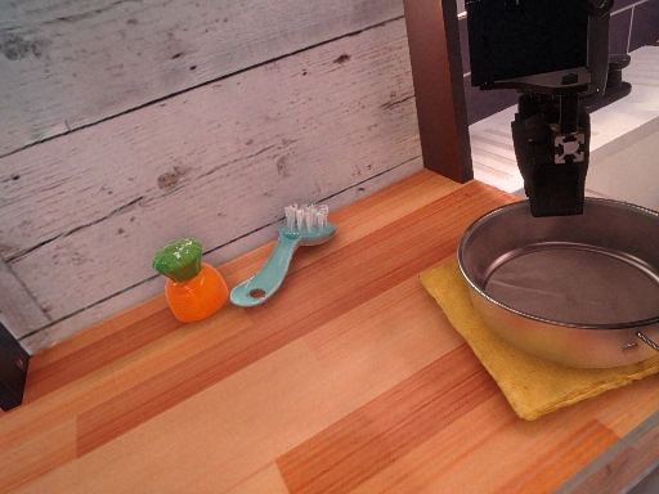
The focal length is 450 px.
Question: I need to know which is nearer the camera, the brush at (290, 237) or the surface at (515, 216).
Options: the brush at (290, 237) | the surface at (515, 216)
Answer: the surface at (515, 216)

Question: If I drew a straight line from the surface at (515, 216) to the brush at (290, 237), how long would it be?
Options: 14 cm | 9 cm
Answer: 14 cm

Question: Let me know the depth of the surface at (3, 453).
Options: 41 cm | 23 cm
Answer: 23 cm

Question: Can you measure the surface at (125, 480) to the surface at (433, 205)?
Options: 76 cm | 25 cm | 36 cm | 52 cm
Answer: 25 cm

